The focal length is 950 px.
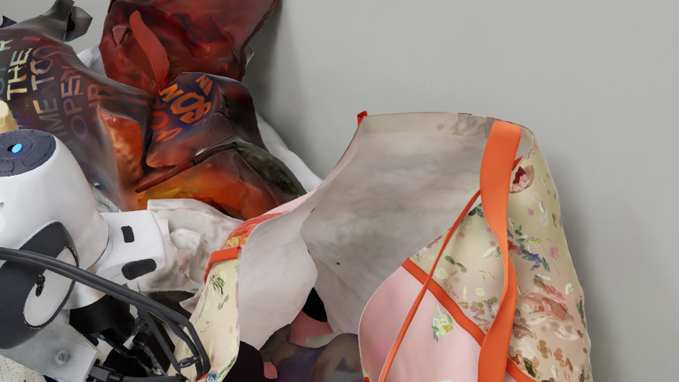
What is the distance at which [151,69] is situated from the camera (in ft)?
3.791

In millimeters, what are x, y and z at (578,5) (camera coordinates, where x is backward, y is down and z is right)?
(-903, -177, 228)

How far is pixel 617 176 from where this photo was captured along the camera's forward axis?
0.943 meters

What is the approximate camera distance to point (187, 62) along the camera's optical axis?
1.177 metres

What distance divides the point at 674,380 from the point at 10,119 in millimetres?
744

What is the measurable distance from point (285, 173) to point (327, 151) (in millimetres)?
214

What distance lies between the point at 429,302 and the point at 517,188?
13.4 cm

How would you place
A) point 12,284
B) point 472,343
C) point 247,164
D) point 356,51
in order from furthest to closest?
point 356,51, point 247,164, point 472,343, point 12,284

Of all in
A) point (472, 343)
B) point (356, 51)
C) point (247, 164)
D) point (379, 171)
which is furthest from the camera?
point (356, 51)

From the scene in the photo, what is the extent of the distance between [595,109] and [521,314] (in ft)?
0.712

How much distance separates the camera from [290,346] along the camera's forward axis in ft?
2.859

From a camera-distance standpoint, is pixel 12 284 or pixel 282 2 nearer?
pixel 12 284

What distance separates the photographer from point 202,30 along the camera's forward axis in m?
1.228

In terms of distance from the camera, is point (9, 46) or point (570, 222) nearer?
point (570, 222)

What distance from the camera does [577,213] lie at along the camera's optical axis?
0.997m

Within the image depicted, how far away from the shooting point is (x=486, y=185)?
2.769ft

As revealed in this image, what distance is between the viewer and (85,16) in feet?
4.415

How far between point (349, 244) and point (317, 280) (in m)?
0.099

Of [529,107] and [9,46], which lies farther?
[9,46]

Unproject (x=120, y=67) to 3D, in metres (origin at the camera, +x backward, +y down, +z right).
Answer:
(-1.196, -0.156, -0.275)

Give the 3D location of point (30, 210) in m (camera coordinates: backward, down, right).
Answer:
(-0.777, 0.016, -0.253)

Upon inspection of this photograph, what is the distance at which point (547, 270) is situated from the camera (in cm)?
90.3

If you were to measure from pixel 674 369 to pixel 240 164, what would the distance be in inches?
20.12
